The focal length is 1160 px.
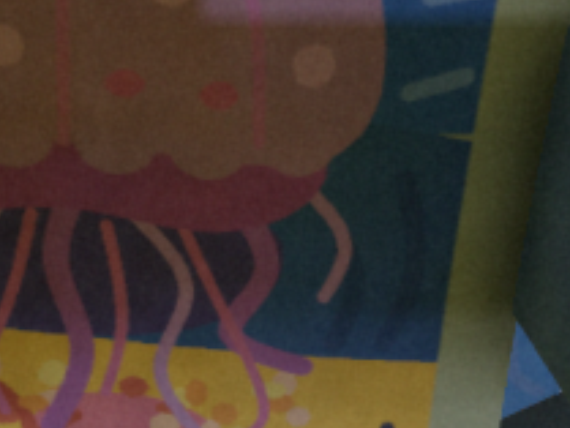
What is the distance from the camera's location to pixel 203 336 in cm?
8.8

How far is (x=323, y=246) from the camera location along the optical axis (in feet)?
0.284

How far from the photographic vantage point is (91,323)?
0.086 metres

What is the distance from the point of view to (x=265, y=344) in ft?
0.293

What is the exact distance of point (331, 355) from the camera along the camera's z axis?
91mm

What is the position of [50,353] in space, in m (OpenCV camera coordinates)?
(-0.018, 0.011, 0.087)

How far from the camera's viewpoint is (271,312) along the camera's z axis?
8.8cm

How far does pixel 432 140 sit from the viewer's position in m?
0.084

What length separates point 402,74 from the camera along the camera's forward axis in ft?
0.266

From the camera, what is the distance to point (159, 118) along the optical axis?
8.0 centimetres
